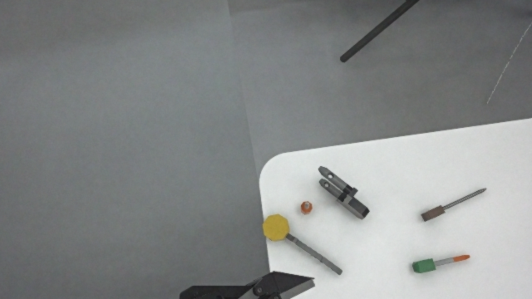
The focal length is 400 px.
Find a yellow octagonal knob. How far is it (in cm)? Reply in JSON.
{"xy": [276, 224], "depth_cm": 44.2}
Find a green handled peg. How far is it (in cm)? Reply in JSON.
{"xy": [427, 265], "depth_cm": 42.2}
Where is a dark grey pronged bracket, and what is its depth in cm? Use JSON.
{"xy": [348, 203], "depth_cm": 43.3}
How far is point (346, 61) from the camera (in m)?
1.40
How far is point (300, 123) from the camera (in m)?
1.34
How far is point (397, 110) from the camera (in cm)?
133.3
